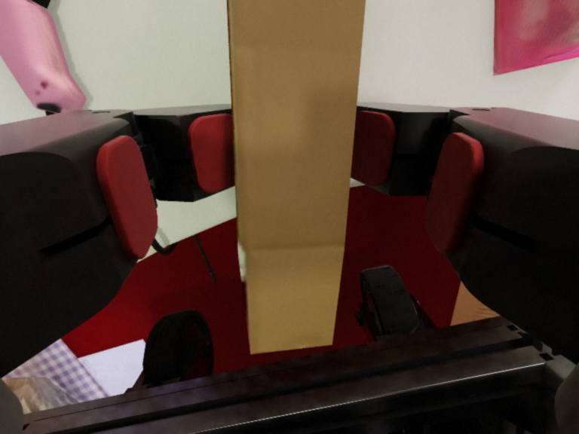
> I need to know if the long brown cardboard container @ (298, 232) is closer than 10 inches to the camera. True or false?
true
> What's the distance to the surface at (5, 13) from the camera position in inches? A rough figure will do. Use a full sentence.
Measured from the camera, the surface at (5, 13) is 6 inches away.
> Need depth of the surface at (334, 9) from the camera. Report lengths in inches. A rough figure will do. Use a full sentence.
The camera sees the surface at (334, 9) at a depth of 4 inches.
